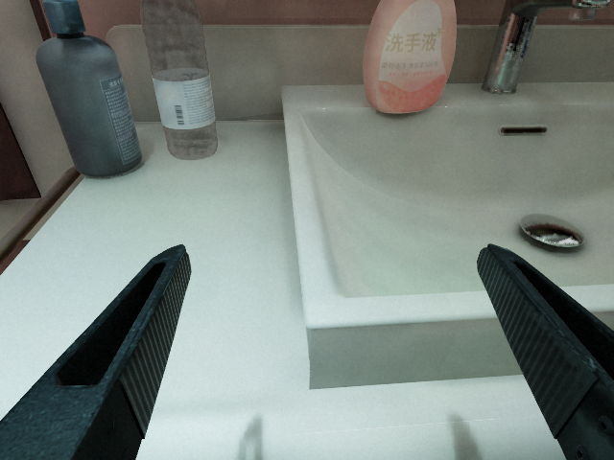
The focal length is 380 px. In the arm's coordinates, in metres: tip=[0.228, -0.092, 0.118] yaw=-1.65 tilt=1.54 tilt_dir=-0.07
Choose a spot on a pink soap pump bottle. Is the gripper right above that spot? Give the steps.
Pink soap pump bottle: at (422, 31)
Spot straight below the gripper: (323, 456)
Offset right in the image: about 0.110 m
Offset up in the image: about 0.354 m
Image right, in the arm's axes = (cos(yaw), sin(yaw)) = (cos(-1.65), sin(-1.65)) = (-0.079, -0.997)
Image up, in the arm's axes = (-sin(yaw), cos(yaw)) = (0.997, -0.079)
Move = offset right * image right + offset up * image up = 0.110 * (-0.079, -0.997) + 0.354 * (0.997, -0.079) = (0.344, -0.138) m
New position = tip + move = (0.228, -0.092) + (0.344, -0.138) = (0.572, -0.230) m
Length of the move = sqrt(0.344^2 + (-0.138)^2) = 0.371 m
Lined up (within 0.02 m)? 0.371 >= 0.02, so no
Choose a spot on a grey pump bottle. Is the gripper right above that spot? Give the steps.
Grey pump bottle: at (77, 60)
Spot straight below the gripper: (323, 456)
Offset right in the image: about -0.226 m
Offset up in the image: about 0.295 m
Image right, in the arm's axes = (cos(yaw), sin(yaw)) = (cos(-1.65), sin(-1.65)) = (-0.079, -0.997)
Image up, in the arm's axes = (-sin(yaw), cos(yaw)) = (0.997, -0.079)
Move = offset right * image right + offset up * image up = -0.226 * (-0.079, -0.997) + 0.295 * (0.997, -0.079) = (0.312, 0.202) m
New position = tip + move = (0.228, -0.092) + (0.312, 0.202) = (0.540, 0.110) m
Length of the move = sqrt(0.312^2 + 0.202^2) = 0.372 m
Lined up (within 0.02 m)? 0.372 >= 0.02, so no
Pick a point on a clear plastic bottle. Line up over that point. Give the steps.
Clear plastic bottle: at (175, 74)
Spot straight below the gripper: (323, 456)
Offset right in the image: about -0.149 m
Offset up in the image: about 0.334 m
Image right, in the arm's axes = (cos(yaw), sin(yaw)) = (cos(-1.65), sin(-1.65)) = (-0.079, -0.997)
Image up, in the arm's axes = (-sin(yaw), cos(yaw)) = (0.997, -0.079)
Move = offset right * image right + offset up * image up = -0.149 * (-0.079, -0.997) + 0.334 * (0.997, -0.079) = (0.345, 0.122) m
New position = tip + move = (0.228, -0.092) + (0.345, 0.122) = (0.573, 0.030) m
Length of the move = sqrt(0.345^2 + 0.122^2) = 0.366 m
Already lined up (within 0.02 m)? 0.366 >= 0.02, so no
